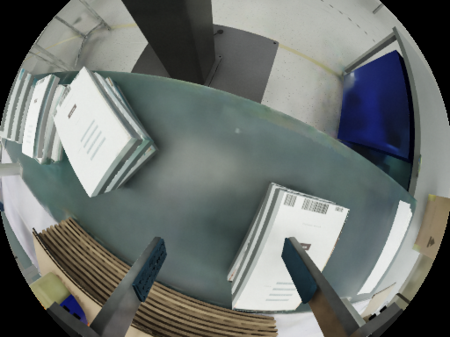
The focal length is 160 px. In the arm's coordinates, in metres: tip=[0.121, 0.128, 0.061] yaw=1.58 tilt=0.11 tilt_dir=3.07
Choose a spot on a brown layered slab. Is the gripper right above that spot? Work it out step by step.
Brown layered slab: pixel (253, 316)
Where the gripper would land: (224, 214)
Error right in the image ≈ 0.057 m
Error up in the image ≈ -0.219 m
Image right, in the arm's axes = (cos(yaw), sin(yaw)) = (cos(1.58), sin(1.58)) = (-0.009, 1.000)
Image up, in the arm's axes = (-sin(yaw), cos(yaw)) = (-1.000, -0.009)
Move = error right × image right + error up × image up = 0.057 × (-0.009, 1.000) + (-0.219) × (-1.000, -0.009) = (0.218, 0.059) m
Goal = tip + move = (0.121, 0.128) + (0.218, 0.059) = (0.339, 0.187) m
Distance to move = √(0.218² + 0.059²) = 0.226 m
Lined up (within 0.02 m)? 0.226 ≥ 0.02, so no
